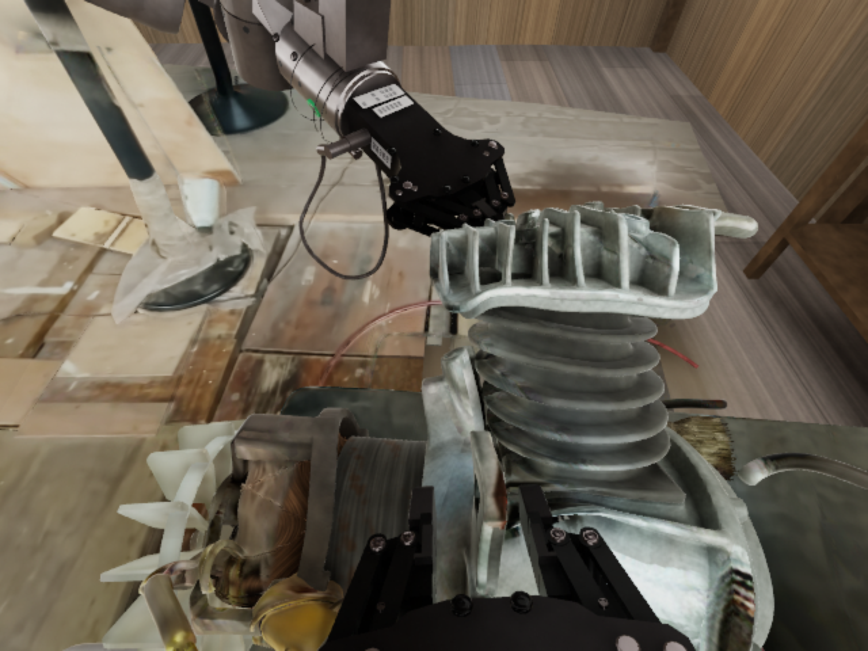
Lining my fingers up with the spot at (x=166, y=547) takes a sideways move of 0.137 metres left.
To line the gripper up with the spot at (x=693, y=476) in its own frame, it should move 0.107 metres right and 0.014 metres down.
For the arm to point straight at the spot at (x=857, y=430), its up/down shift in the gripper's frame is 0.094 metres down.
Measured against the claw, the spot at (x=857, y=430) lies right.
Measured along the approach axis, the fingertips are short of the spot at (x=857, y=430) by 0.217 metres.
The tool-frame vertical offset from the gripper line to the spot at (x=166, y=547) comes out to 0.036 metres down.
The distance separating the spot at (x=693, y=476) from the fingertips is 0.113 metres.
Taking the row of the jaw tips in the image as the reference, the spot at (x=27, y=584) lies below it.
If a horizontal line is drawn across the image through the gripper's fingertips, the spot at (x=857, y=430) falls above it.
